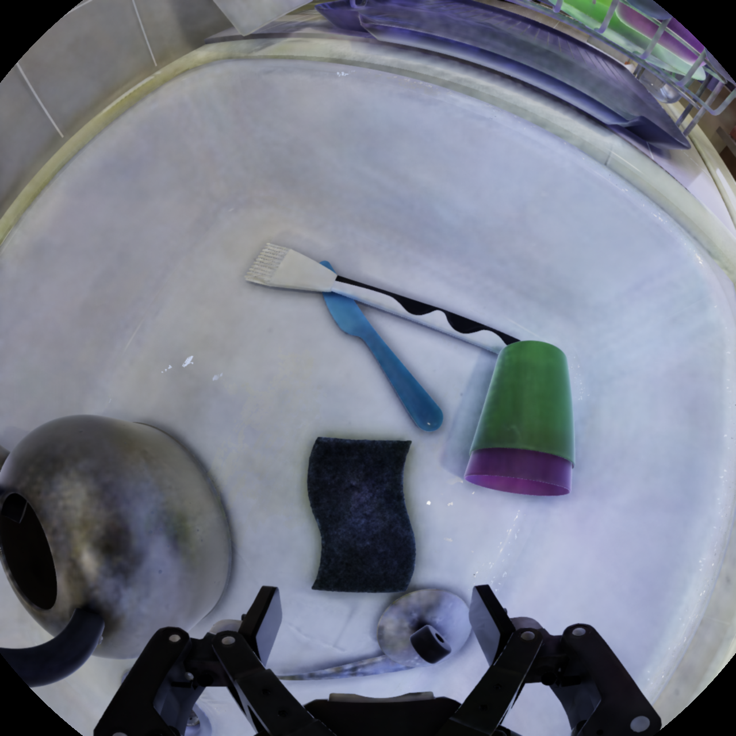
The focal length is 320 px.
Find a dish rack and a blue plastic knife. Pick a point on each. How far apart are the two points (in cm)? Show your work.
Dish rack: pixel (496, 30), depth: about 16.4 cm
Blue plastic knife: pixel (428, 407), depth: about 23.6 cm
Difference in the image plane: about 36.1 cm
Depth difference = 23.6 - 16.4 = 7.2 cm
Straight-line distance = sqrt(difference in the image plane^2 + depth difference^2) = sqrt(36.1^2 + 7.2^2) = 36.8 cm
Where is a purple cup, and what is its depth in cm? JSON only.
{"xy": [533, 474], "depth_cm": 15.9}
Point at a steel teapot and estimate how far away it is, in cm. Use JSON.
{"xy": [78, 567], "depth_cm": 9.1}
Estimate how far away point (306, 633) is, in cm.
19.1
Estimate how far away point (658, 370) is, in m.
0.168
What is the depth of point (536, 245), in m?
0.205
